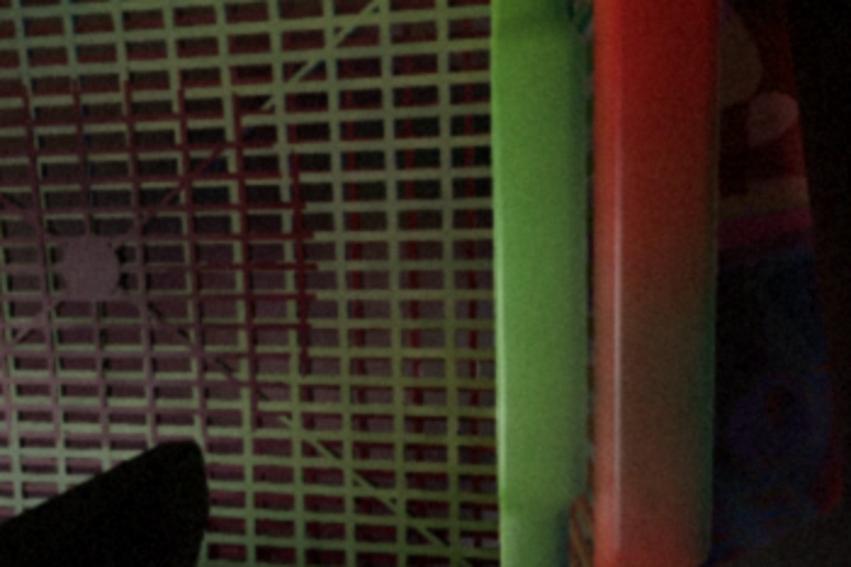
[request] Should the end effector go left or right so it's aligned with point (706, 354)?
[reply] Right
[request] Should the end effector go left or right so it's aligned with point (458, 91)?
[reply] Left
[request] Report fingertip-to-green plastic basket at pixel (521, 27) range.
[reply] Approximately 0.073 m
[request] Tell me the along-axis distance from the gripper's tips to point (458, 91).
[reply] Approximately 0.354 m
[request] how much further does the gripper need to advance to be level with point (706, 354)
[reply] Approximately 0.016 m
